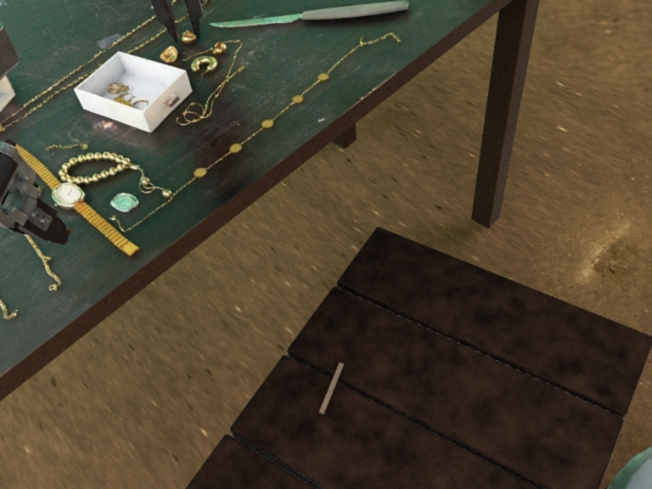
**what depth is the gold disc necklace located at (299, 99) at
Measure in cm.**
59.9

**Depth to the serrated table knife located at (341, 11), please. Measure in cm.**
67.6

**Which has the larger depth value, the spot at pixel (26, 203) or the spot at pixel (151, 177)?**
spot at pixel (151, 177)

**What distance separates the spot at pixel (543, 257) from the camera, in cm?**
130.8

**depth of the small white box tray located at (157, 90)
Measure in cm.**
62.6

